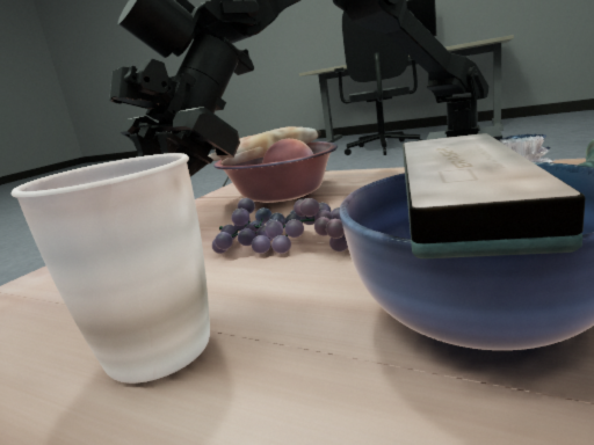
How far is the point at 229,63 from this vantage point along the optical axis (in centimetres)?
47.7

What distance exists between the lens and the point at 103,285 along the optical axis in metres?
0.190

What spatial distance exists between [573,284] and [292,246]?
252 mm

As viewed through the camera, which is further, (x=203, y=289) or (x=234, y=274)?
(x=234, y=274)

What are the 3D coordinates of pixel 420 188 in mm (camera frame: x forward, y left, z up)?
(162, -49, 14)

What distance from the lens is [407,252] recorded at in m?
0.166

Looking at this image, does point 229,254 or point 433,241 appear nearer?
point 433,241

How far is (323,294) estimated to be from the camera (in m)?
0.282

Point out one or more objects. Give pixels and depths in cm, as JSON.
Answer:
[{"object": "red brown bowl", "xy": [277, 188], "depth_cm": 50.9}, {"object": "dark purple grapes", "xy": [318, 211], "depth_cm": 35.8}, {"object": "white cup", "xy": [95, 246], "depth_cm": 18.3}]

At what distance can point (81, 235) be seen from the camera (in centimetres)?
18.1

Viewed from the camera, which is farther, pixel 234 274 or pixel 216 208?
pixel 216 208

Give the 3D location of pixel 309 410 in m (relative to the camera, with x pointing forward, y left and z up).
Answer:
(0.183, -0.005, -0.084)

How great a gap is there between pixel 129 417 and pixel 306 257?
187 mm

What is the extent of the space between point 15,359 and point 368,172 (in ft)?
1.631

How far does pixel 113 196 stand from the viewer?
0.179m

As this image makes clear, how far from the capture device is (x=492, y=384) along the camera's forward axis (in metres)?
0.181

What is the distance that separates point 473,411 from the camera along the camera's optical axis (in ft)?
0.552

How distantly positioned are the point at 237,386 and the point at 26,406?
0.377 ft
